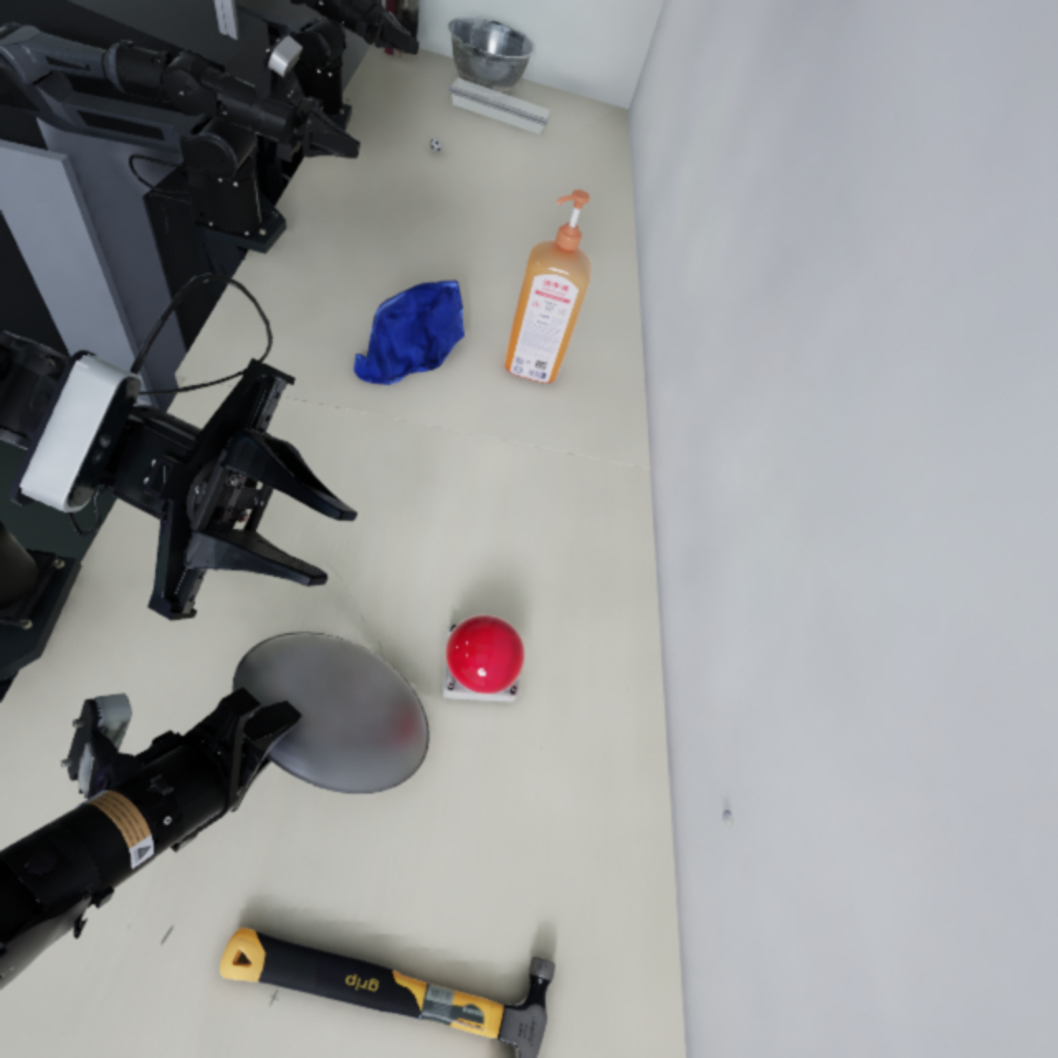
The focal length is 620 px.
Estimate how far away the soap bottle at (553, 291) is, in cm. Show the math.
Actual size: about 29.1 cm
Opposite edges: (531, 379), (579, 190)
Size in the image = sqrt((579 - 531)^2 + (379 - 190)^2) = 195 px
Distance from the camera = focal length * actual size / size in the image = 620 * 29.1 / 195 = 92.5 cm
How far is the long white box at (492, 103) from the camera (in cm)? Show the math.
Actual size: about 24.7 cm
Opposite edges: (448, 88), (546, 123)
Size in the image = sqrt((546 - 448)^2 + (123 - 88)^2) = 104 px
Distance from the camera = focal length * actual size / size in the image = 620 * 24.7 / 104 = 147.2 cm
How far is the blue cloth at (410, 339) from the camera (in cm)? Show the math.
Actual size: about 11.9 cm
Opposite edges: (395, 295), (421, 371)
Size in the image = sqrt((421 - 395)^2 + (371 - 295)^2) = 80 px
Distance from the camera = focal length * actual size / size in the image = 620 * 11.9 / 80 = 92.2 cm
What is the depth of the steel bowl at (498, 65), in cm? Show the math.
Actual size: about 19.0 cm
Opposite edges: (451, 40), (527, 66)
Size in the image = sqrt((527 - 451)^2 + (66 - 40)^2) = 80 px
Distance from the camera = focal length * actual size / size in the image = 620 * 19.0 / 80 = 147.2 cm
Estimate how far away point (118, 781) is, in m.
0.418
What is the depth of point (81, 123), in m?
0.901
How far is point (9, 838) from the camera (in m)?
0.547
